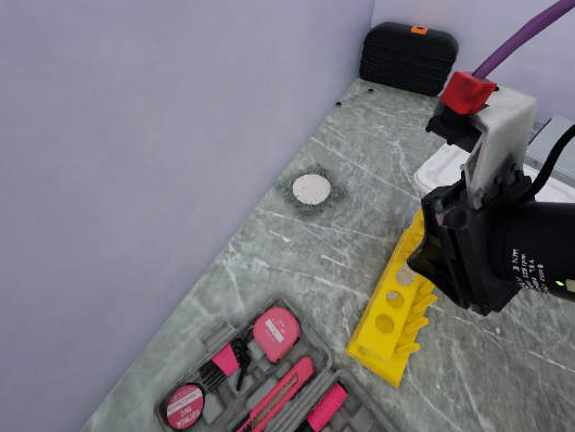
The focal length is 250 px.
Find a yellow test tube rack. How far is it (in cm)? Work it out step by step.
Location: (382, 327)
Edge pixels: (378, 282), (427, 306)
Apparent size = √((427 - 378)² + (306 - 282)²) = 55 px
Physical size ≈ 8.3 cm
Distance from the camera = focal length × physical size / apparent size = 250 × 8.3 / 55 = 37.7 cm
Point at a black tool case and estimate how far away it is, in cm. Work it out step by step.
Location: (383, 47)
Edge pixels: (363, 45), (452, 67)
Apparent size = √((452 - 363)² + (67 - 45)²) = 92 px
Physical size ≈ 24.3 cm
Distance from the camera = focal length × physical size / apparent size = 250 × 24.3 / 92 = 66.0 cm
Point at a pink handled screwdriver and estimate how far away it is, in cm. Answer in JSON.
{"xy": [308, 428], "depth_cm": 28.4}
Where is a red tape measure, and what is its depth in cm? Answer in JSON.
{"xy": [273, 327], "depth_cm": 34.0}
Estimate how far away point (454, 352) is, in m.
0.350
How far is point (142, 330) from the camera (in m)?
0.334
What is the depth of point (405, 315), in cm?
29.1
